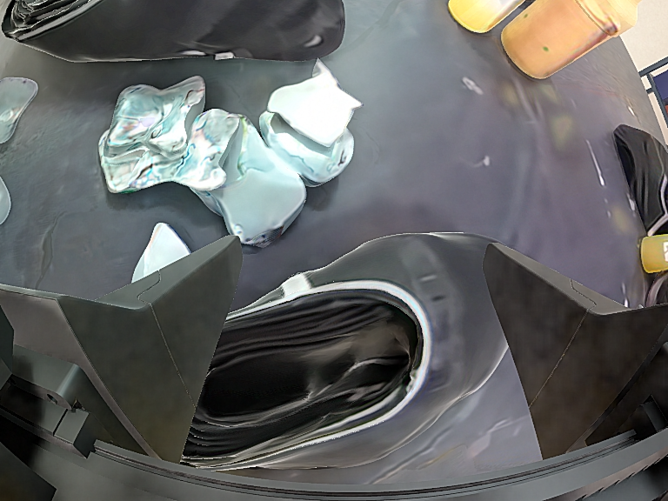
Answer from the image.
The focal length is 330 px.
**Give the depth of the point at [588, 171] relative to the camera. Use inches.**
14.3

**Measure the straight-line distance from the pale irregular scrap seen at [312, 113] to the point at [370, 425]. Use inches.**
8.8

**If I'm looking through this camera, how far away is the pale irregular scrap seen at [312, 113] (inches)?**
8.8

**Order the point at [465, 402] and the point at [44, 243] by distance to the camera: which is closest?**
point at [44, 243]

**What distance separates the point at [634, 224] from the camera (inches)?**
15.8

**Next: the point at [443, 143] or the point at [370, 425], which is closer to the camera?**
point at [370, 425]

